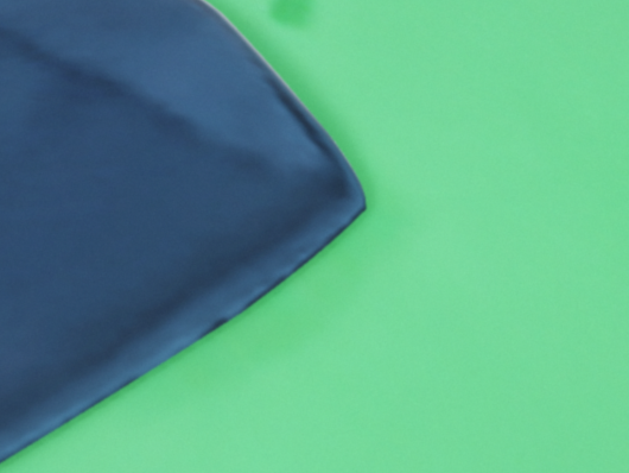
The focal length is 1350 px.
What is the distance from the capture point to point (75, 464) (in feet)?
0.983

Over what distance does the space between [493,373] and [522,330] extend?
1.3cm

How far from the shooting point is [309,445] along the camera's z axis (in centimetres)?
30.0

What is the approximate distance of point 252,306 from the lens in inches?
12.69

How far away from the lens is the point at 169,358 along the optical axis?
12.31 inches

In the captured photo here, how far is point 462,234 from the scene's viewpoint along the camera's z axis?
1.089 ft

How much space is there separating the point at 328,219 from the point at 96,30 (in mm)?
86

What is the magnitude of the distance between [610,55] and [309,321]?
11.4cm

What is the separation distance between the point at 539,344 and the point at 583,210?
40 mm

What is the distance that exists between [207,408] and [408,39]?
0.406 ft

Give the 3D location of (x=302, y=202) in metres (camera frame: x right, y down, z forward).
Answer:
(-0.003, -0.008, 0.332)

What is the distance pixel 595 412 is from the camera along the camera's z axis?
0.992 feet

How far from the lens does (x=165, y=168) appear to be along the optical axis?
333mm

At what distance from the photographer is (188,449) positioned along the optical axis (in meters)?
0.301

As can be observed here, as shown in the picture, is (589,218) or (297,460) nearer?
(297,460)

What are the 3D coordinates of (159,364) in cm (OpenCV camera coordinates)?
(-3.6, 3.0, 31.2)

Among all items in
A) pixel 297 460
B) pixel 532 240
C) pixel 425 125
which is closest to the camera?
pixel 297 460

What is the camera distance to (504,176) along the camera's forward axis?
0.342 m

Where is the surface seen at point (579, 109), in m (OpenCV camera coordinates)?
(0.068, -0.033, 0.354)

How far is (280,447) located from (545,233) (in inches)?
3.34

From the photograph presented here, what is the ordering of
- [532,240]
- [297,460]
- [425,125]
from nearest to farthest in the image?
[297,460]
[532,240]
[425,125]

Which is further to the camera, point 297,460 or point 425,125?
point 425,125

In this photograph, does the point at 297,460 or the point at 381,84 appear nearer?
the point at 297,460
